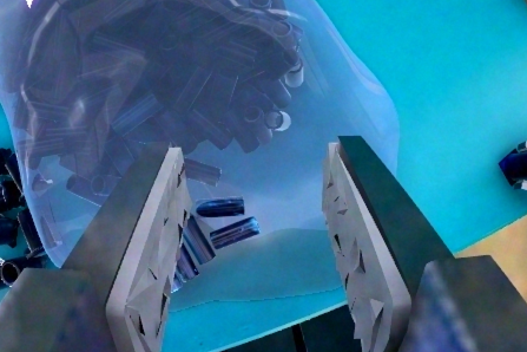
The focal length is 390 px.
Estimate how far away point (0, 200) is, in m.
0.245
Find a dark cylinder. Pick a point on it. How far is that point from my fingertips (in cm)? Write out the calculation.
Where the fingertips would meet: at (255, 179), depth ≈ 7.2 cm
Dark cylinder: at (250, 230), depth ≈ 24.6 cm
Forward = object depth − fingertip depth = 24.6 − 7.2 = 17.4 cm
Right of the fingertips ≈ 0.0 cm
Down from the fingertips ≈ 2.9 cm
Straight-line distance = √(forward² + right² + down²) = √(17.4² + 0.0² + 2.9²) = 17.6 cm
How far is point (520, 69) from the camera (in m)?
0.251
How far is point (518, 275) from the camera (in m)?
0.641
